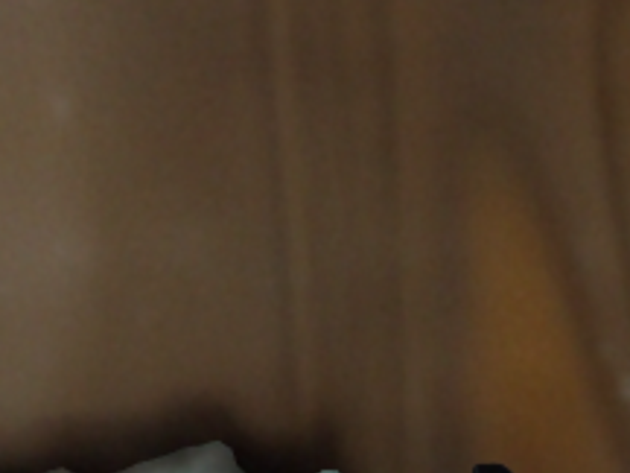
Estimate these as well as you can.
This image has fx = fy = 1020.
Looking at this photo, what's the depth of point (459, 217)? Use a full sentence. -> The camera sees point (459, 217) at a depth of 13.6 cm.
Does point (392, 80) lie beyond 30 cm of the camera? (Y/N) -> N
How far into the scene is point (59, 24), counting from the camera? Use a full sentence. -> The depth of point (59, 24) is 14.3 cm.
